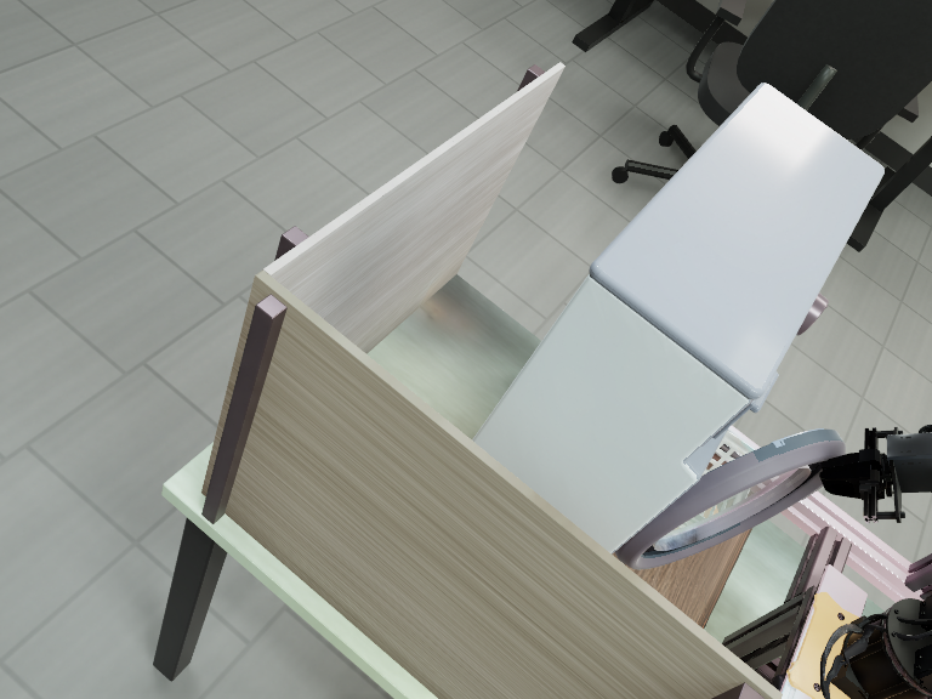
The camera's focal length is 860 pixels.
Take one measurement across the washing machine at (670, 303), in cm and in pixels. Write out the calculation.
Real size ≈ 14.2 cm
Edges: (601, 251), (771, 378)
Size in the image = √((771 − 601)² + (378 − 251)²) = 212 px
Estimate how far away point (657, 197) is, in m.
0.655
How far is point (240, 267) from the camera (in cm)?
219.9
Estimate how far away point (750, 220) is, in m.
0.680
